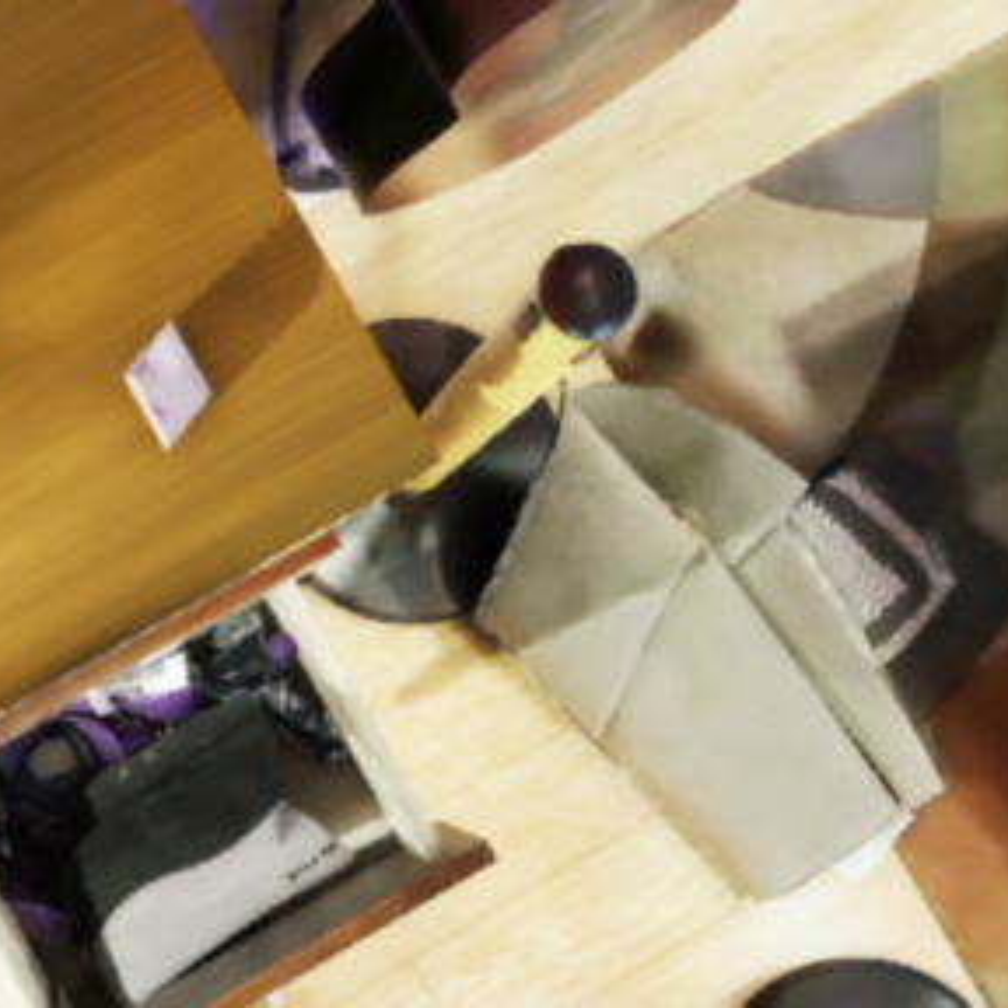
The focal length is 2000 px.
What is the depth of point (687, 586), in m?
2.209
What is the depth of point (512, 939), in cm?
227.4
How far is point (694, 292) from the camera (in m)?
2.353
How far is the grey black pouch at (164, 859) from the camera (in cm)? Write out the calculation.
True size ≈ 17.0 cm
Opposite edges: (73, 916), (279, 788)
Size in the image = √((279 - 73)² + (916 - 788)²) = 243 px
Depth = focal length · true size / size in the image = 2000 · 17.0 / 243 = 139.9 cm
